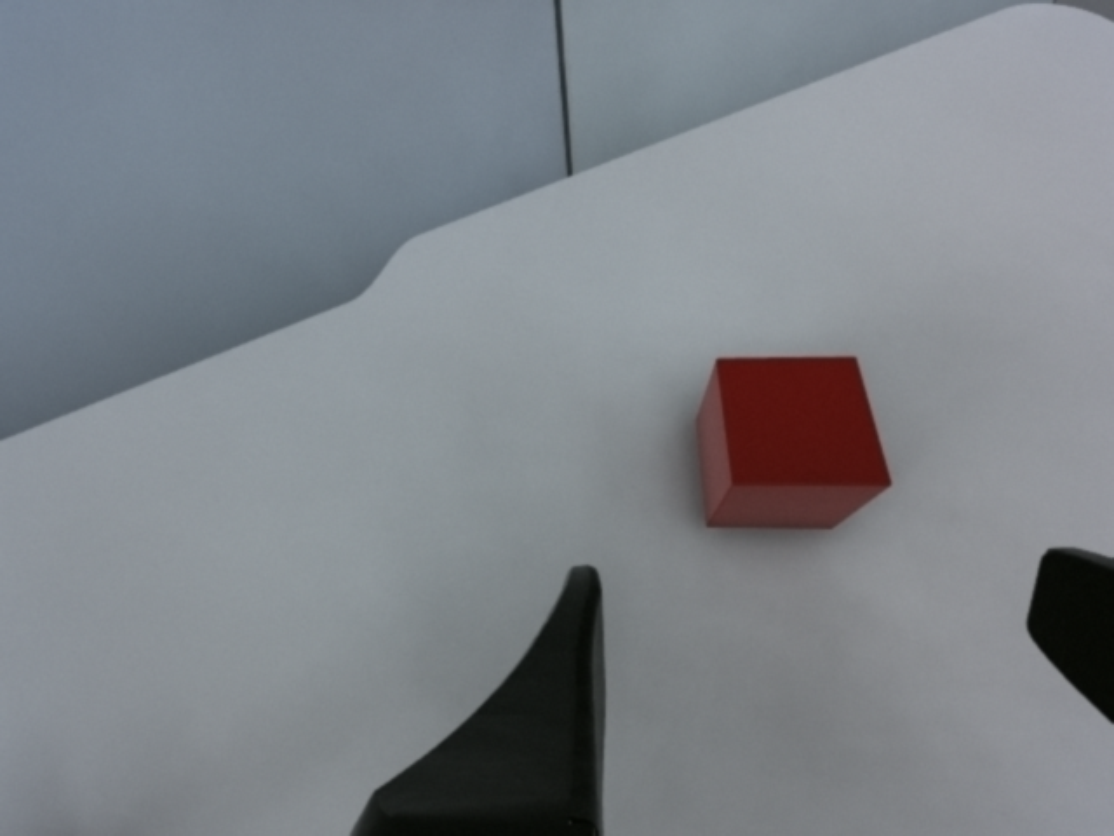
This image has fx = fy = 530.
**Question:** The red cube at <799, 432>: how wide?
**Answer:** 6.1 centimeters.

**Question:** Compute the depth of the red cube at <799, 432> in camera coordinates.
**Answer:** 16.7 centimeters.

